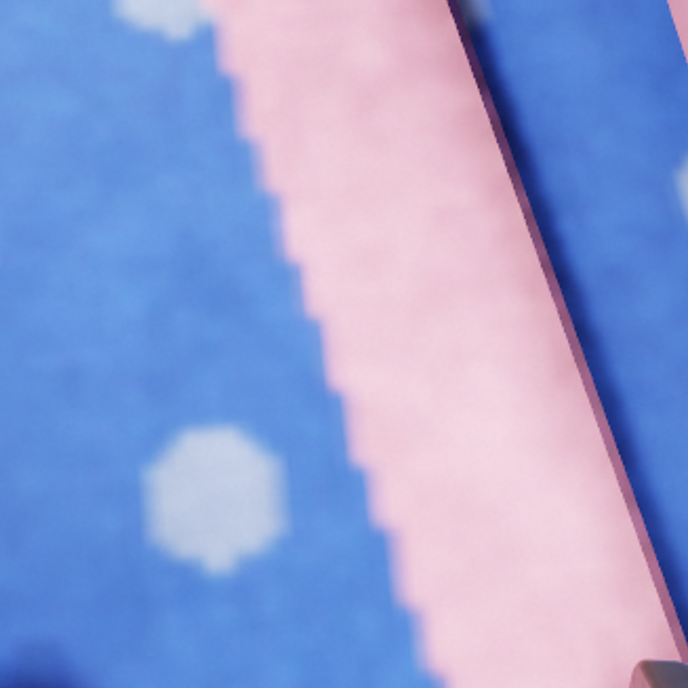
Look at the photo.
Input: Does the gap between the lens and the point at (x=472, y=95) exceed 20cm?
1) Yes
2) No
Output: 2)
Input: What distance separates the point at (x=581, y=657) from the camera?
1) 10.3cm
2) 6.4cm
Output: 1)
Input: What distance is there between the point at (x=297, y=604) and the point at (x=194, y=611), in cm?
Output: 0.6cm
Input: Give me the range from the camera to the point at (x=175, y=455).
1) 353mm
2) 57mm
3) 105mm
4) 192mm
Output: 3)
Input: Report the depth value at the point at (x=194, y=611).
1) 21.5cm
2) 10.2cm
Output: 2)
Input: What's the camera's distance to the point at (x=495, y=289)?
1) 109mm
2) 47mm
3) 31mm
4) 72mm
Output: 1)
